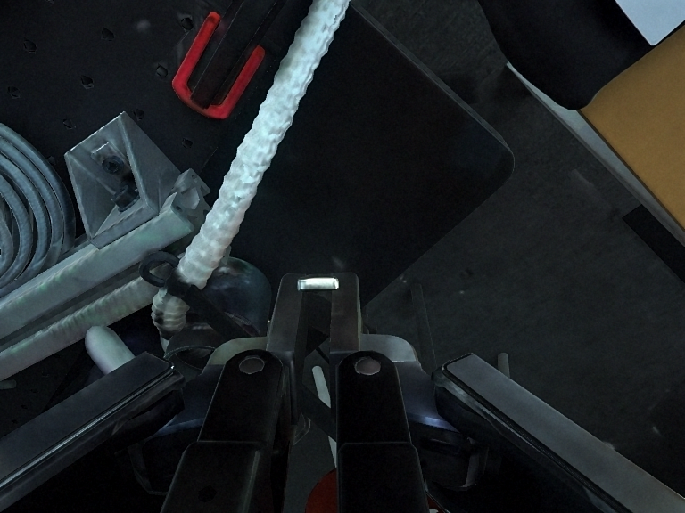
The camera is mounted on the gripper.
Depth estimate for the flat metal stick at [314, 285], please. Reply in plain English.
Along the camera's viewing axis, the flat metal stick at [314, 285] is 12.1cm out.
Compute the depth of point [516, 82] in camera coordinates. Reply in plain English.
The scene depth at point [516, 82] is 102.0cm.
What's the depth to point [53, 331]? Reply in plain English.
In camera coordinates, point [53, 331] has a depth of 26.3cm.
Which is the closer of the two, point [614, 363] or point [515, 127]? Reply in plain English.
Between point [614, 363] and point [515, 127], the one more in the foreground is point [515, 127].
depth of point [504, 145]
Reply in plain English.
The camera sees point [504, 145] at a depth of 25.6cm.
